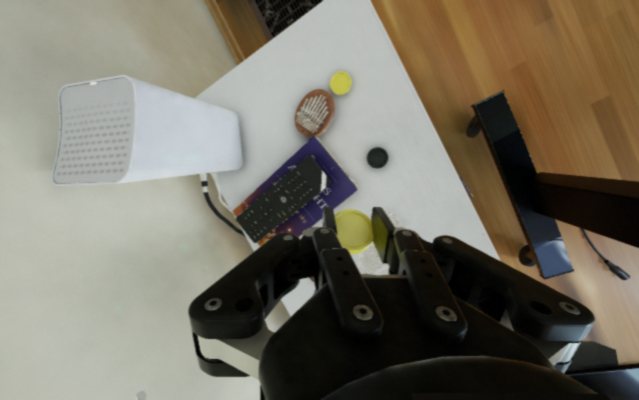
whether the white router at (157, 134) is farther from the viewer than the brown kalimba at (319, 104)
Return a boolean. False
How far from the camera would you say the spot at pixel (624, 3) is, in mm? 763 millimetres.
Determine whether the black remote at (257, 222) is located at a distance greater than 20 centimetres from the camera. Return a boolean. True
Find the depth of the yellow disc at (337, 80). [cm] 36.5 centimetres.
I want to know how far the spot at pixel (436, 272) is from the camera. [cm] 9.2 centimetres.
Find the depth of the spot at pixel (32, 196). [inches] 9.6 inches.
